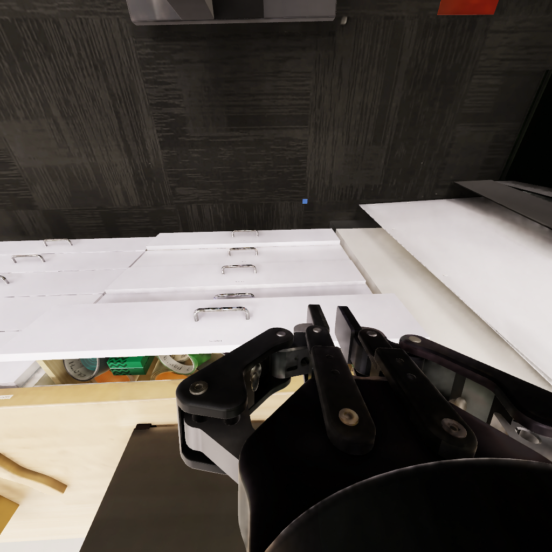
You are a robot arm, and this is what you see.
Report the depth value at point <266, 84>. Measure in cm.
approx. 87.2 cm
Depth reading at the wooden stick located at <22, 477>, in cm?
approx. 51.2 cm
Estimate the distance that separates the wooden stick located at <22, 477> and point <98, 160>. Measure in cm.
approx. 105.9 cm
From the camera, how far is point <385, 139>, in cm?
approx. 98.2 cm
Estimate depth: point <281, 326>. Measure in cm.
approx. 44.6 cm
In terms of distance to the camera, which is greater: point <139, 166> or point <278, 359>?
point <139, 166>
